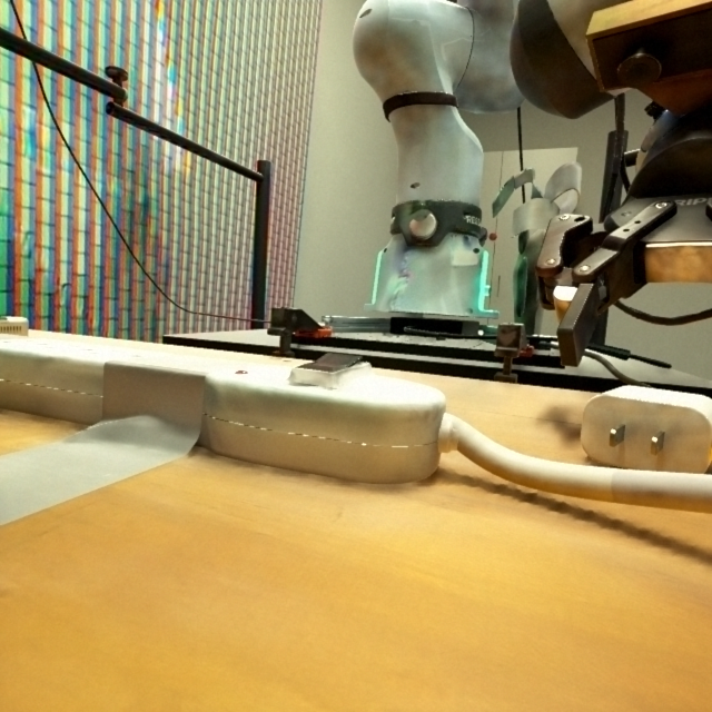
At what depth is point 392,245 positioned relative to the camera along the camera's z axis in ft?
2.119

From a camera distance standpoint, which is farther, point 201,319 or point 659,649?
point 201,319

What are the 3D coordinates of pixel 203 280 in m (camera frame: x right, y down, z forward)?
(-0.438, -0.215, 1.399)

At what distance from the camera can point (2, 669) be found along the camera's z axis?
2.72 inches

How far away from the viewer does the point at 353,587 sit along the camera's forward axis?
9.5 cm

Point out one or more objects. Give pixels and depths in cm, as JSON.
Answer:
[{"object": "white power strip", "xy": [401, 419], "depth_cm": 14.9}, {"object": "duct tape", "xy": [156, 427], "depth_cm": 17.8}, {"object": "white power cord", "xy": [625, 488], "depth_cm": 12.7}]

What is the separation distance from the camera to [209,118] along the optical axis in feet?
4.365

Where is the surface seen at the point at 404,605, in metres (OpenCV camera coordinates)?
(0.009, 0.046, 0.090)

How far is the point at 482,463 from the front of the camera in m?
0.155

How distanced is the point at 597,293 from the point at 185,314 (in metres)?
1.257

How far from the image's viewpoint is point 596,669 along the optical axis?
7.7cm

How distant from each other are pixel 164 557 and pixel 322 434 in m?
0.061

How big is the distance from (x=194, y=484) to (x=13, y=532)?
45 millimetres

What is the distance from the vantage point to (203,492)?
13.7 centimetres

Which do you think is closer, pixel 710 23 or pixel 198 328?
pixel 710 23

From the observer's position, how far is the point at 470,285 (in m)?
0.611

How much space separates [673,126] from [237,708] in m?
0.340

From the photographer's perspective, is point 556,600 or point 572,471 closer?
point 556,600
